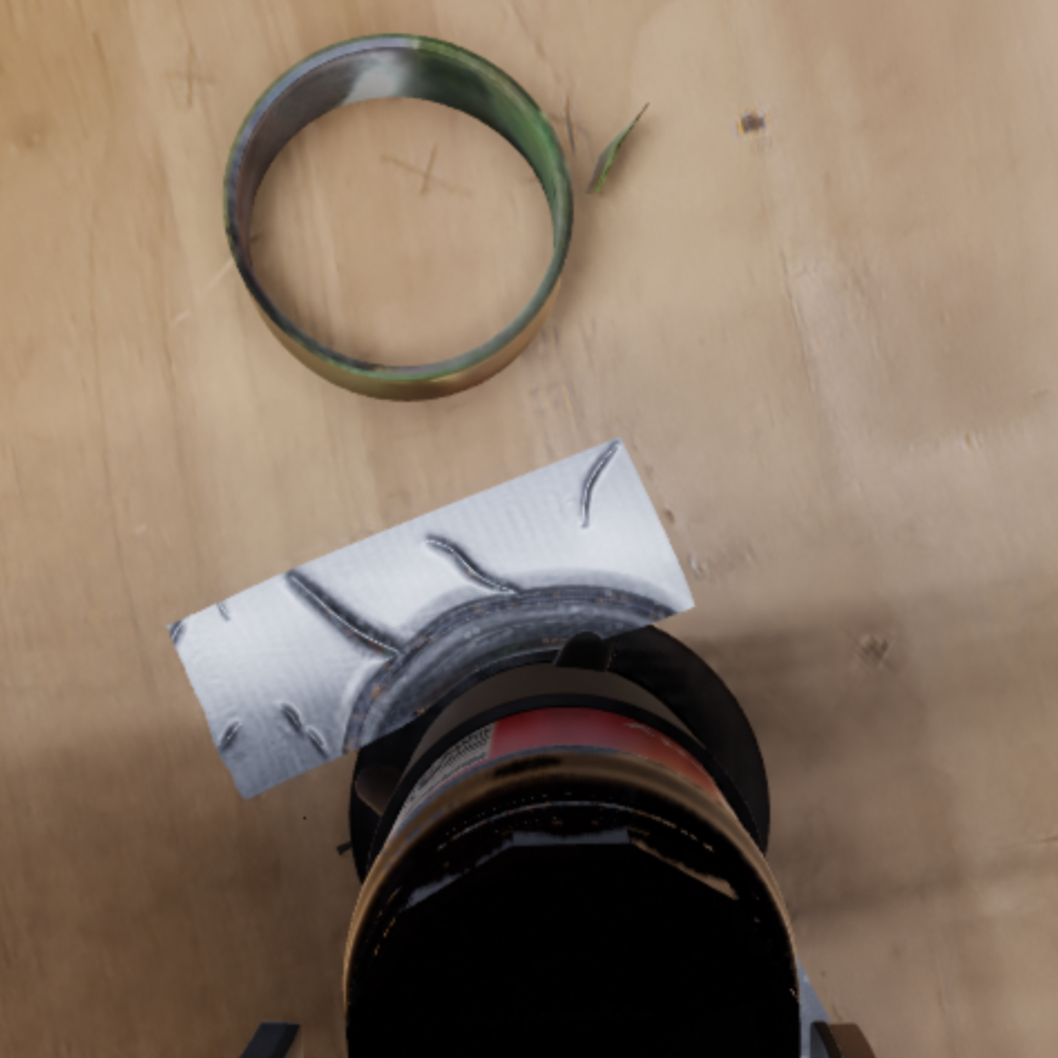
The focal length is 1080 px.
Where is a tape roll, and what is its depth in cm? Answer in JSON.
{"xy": [387, 72], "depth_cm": 26.5}
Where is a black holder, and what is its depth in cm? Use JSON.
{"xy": [659, 672], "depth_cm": 26.8}
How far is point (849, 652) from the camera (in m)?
0.28
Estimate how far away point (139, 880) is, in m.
0.27
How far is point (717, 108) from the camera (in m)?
0.28
